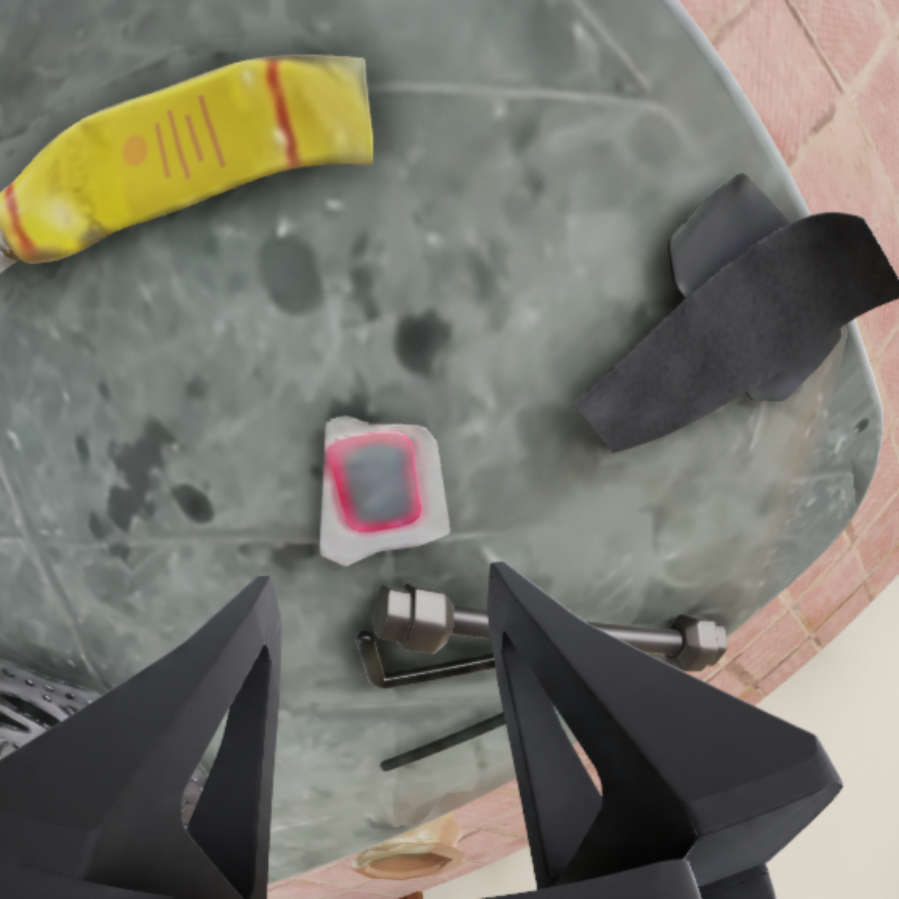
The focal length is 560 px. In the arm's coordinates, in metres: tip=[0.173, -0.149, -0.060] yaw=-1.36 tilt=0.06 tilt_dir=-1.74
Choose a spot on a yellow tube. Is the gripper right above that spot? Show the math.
Yellow tube: at (208, 125)
Going straight down, the gripper lands at: (370, 498)
Gap right in the picture ≈ -0.028 m
Gap up in the picture ≈ 0.093 m
Picture right, in the arm's axes = (cos(yaw), sin(yaw)) = (cos(-1.36), sin(-1.36)) = (0.209, -0.978)
Picture up, in the arm's axes = (-sin(yaw), cos(yaw)) = (0.978, 0.209)
Move = gap right · picture right + gap up · picture up = -0.028 · (0.209, -0.978) + 0.093 · (0.978, 0.209) = (0.085, 0.047) m
New position = tip + move = (0.173, -0.149) + (0.085, 0.047) = (0.258, -0.102) m
Distance to move = √(0.085² + 0.047²) = 0.097 m
Lined up (within 0.02 m)? 0.097 ≥ 0.02, so no
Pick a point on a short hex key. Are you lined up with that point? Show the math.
Short hex key: at (473, 667)
Going straight down, the gripper lands at: (370, 498)
Gap right in the picture ≈ 0.029 m
Gap up in the picture ≈ -0.069 m
Picture right, in the arm's axes = (cos(yaw), sin(yaw)) = (cos(-1.36), sin(-1.36)) = (0.209, -0.978)
Picture up, in the arm's axes = (-sin(yaw), cos(yaw)) = (0.978, 0.209)
Move = gap right · picture right + gap up · picture up = 0.029 · (0.209, -0.978) + (-0.069) · (0.978, 0.209) = (-0.061, -0.043) m
New position = tip + move = (0.173, -0.149) + (-0.061, -0.043) = (0.112, -0.192) m
Distance to move = √((-0.061)² + (-0.043)²) = 0.075 m
Lined up (within 0.02 m)? 0.075 ≥ 0.02, so no
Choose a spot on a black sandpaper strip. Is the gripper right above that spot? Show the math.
Black sandpaper strip: at (799, 289)
Going straight down, the gripper lands at: (370, 498)
Gap right in the picture ≈ 0.117 m
Gap up in the picture ≈ 0.056 m
Picture right, in the arm's axes = (cos(yaw), sin(yaw)) = (cos(-1.36), sin(-1.36)) = (0.209, -0.978)
Picture up, in the arm's axes = (-sin(yaw), cos(yaw)) = (0.978, 0.209)
Move = gap right · picture right + gap up · picture up = 0.117 · (0.209, -0.978) + 0.056 · (0.978, 0.209) = (0.079, -0.103) m
New position = tip + move = (0.173, -0.149) + (0.079, -0.103) = (0.252, -0.252) m
Distance to move = √(0.079² + (-0.103)²) = 0.130 m
Lined up (within 0.02 m)? 0.130 ≥ 0.02, so no
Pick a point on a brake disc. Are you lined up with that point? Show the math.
Brake disc: at (10, 682)
Going straight down, the gripper lands at: (370, 498)
Gap right in the picture ≈ -0.151 m
Gap up in the picture ≈ -0.079 m
Picture right, in the arm's axes = (cos(yaw), sin(yaw)) = (cos(-1.36), sin(-1.36)) = (0.209, -0.978)
Picture up, in the arm's axes = (-sin(yaw), cos(yaw)) = (0.978, 0.209)
Move = gap right · picture right + gap up · picture up = -0.151 · (0.209, -0.978) + (-0.079) · (0.978, 0.209) = (-0.109, 0.131) m
New position = tip + move = (0.173, -0.149) + (-0.109, 0.131) = (0.064, -0.018) m
Distance to move = √((-0.109)² + 0.131²) = 0.170 m
Lined up (within 0.02 m)? 0.170 ≥ 0.02, so no
